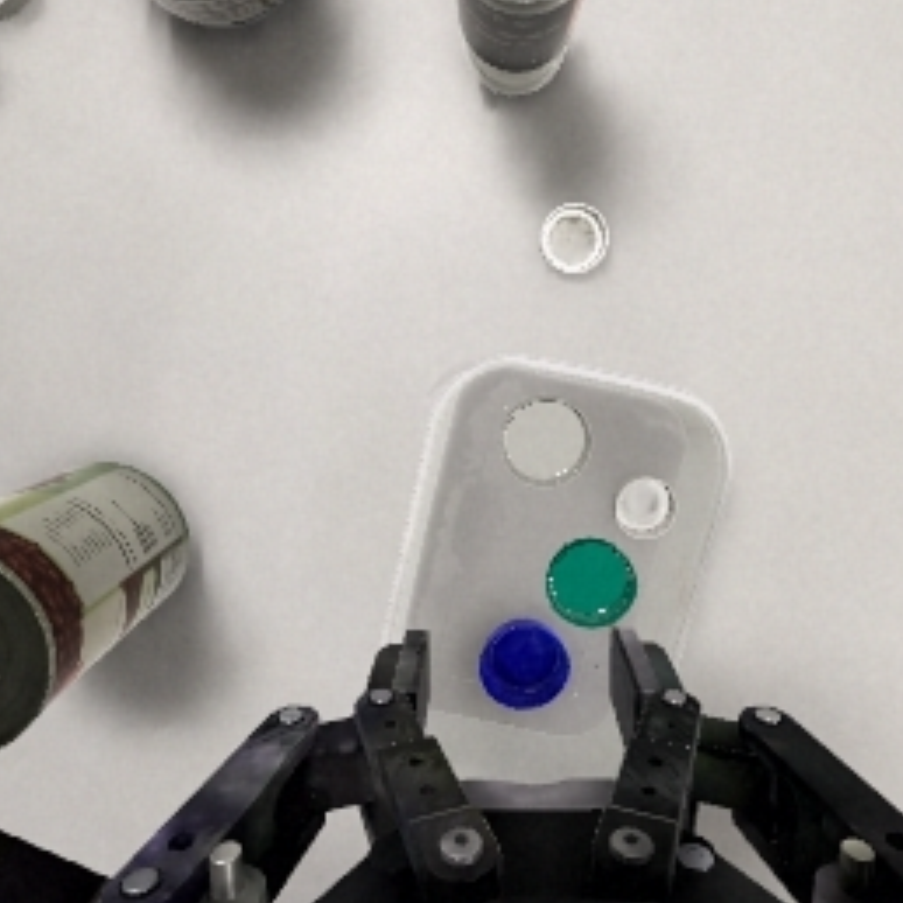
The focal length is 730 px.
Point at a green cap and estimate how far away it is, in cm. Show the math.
Pixel: (607, 575)
Opposite edges: (558, 553), (622, 617)
Size in the image = √((622 - 558)² + (617 - 553)²) = 91 px
Real size ≈ 4.1 cm
Depth = focal length × real size / size in the image = 730 × 4.1 / 91 = 32.9 cm
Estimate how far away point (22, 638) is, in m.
0.230
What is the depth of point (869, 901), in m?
0.117
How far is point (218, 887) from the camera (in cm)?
11.7
